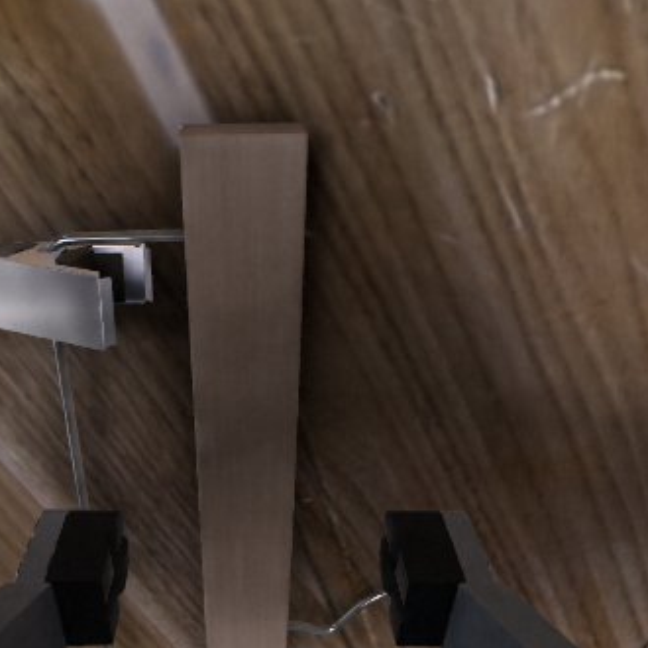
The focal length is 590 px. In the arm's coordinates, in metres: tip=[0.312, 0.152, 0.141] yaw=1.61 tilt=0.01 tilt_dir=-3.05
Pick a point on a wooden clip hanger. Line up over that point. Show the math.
Wooden clip hanger: pixel (250, 487)
Spot straight below the gripper: (253, 391)
Gap right in the picture ~ 0.000 m
Gap up in the picture ~ -0.035 m
Picture right, in the arm's axes = (cos(yaw), sin(yaw)) = (cos(1.61), sin(1.61)) = (-0.039, 0.999)
Picture up, in the arm's axes = (-sin(yaw), cos(yaw)) = (-0.999, -0.039)
Move = gap right * picture right + gap up * picture up = 0.000 * (-0.039, 0.999) + (-0.035) * (-0.999, -0.039) = (0.035, 0.001) m
New position = tip + move = (0.312, 0.152) + (0.035, 0.001) = (0.347, 0.153) m
Length of the move = sqrt(0.035**2 + 0.001**2) = 0.035 m
Already lined up (within 0.02 m)? 0.035 >= 0.02, so no
